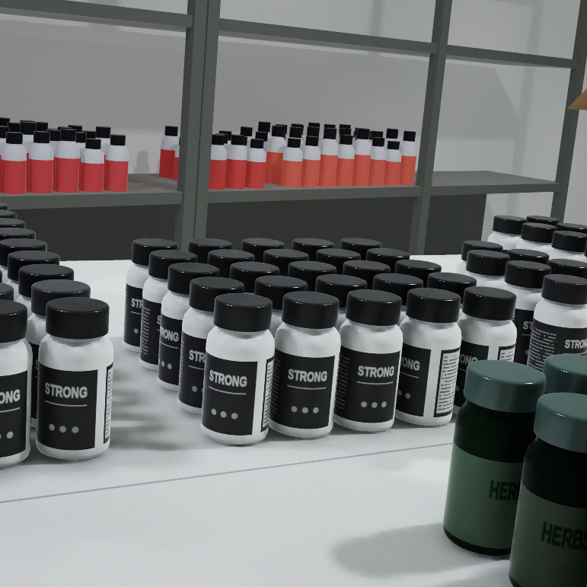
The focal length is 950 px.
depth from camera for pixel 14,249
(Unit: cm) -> 78.3 centimeters
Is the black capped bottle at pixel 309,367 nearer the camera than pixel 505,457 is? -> No
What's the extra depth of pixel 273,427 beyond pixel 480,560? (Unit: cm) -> 16.1 centimeters
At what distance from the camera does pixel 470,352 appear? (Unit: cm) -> 75.5 centimeters
